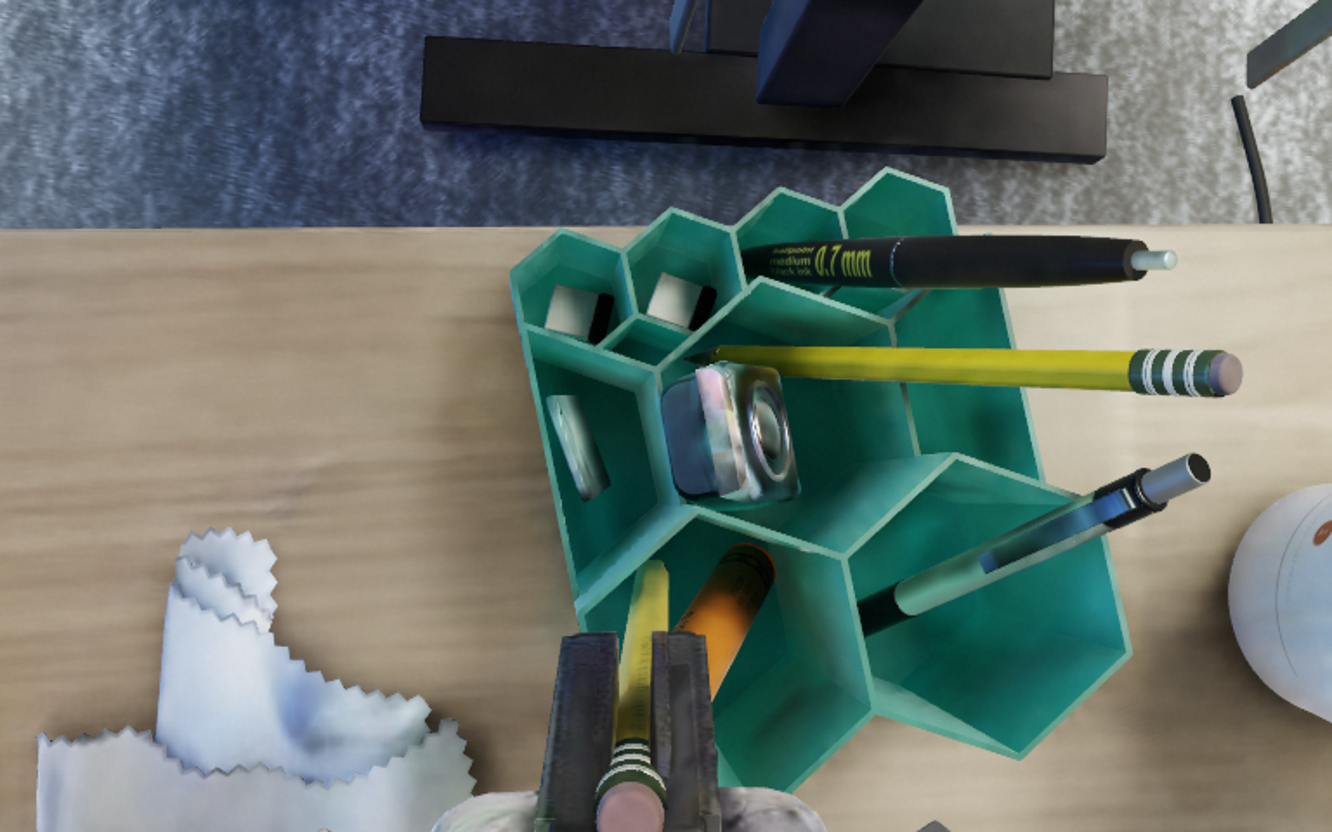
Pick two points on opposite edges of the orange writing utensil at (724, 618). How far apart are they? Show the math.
True size ~ 1.4 cm
Opposite edges: (692, 601), (748, 630)
Size in the image = sqrt((748 - 692)**2 + (630 - 601)**2) = 63 px
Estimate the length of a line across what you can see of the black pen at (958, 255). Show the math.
True size ~ 1.0 cm
Opposite edges: (958, 235), (958, 289)
Size in the image = 289 - 235 = 54 px
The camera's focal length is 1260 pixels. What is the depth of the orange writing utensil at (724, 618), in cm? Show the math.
Distance from the camera = focal length * true size / size in the image = 1260 * 1.4 / 63 = 28.0 cm
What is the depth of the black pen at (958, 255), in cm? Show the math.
Distance from the camera = focal length * true size / size in the image = 1260 * 1.0 / 54 = 23.3 cm
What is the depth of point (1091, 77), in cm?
108.4
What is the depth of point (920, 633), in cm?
32.5
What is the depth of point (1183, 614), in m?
0.333
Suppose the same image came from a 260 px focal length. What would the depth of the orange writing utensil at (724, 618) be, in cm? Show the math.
Distance from the camera = focal length * true size / size in the image = 260 * 1.4 / 63 = 5.8 cm
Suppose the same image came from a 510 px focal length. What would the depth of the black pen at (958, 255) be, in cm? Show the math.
Distance from the camera = focal length * true size / size in the image = 510 * 1.0 / 54 = 9.4 cm
